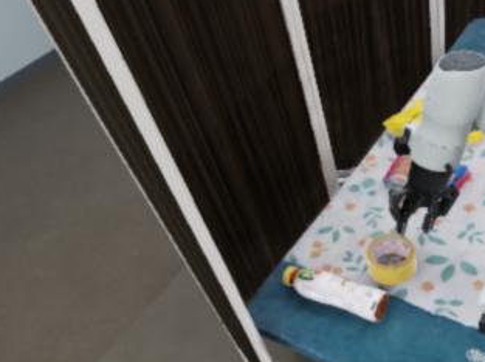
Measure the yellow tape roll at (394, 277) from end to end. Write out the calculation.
Actual size: about 10.9 cm
Edge pixels: (391, 233), (391, 284)
Size in pixels = 284 - 233 = 51 px
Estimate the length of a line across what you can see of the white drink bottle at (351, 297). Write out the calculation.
Actual size: about 20.7 cm
Edge pixels: (289, 276), (387, 309)
Size in pixels = sqrt((387 - 289)^2 + (309 - 276)^2) = 103 px
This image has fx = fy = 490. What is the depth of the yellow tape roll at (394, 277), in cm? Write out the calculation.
Distance = focal length * actual size / size in pixels = 490 * 10.9 / 51 = 104.7 cm
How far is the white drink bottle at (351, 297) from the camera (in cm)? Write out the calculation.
Distance = focal length * actual size / size in pixels = 490 * 20.7 / 103 = 98.5 cm
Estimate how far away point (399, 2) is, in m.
1.628
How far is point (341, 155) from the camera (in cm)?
208.2
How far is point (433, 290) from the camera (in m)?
0.956
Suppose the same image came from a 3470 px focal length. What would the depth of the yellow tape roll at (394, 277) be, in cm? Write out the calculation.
Distance = focal length * actual size / size in pixels = 3470 * 10.9 / 51 = 741.6 cm
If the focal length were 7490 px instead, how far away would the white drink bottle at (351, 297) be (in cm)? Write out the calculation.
Distance = focal length * actual size / size in pixels = 7490 * 20.7 / 103 = 1505.3 cm
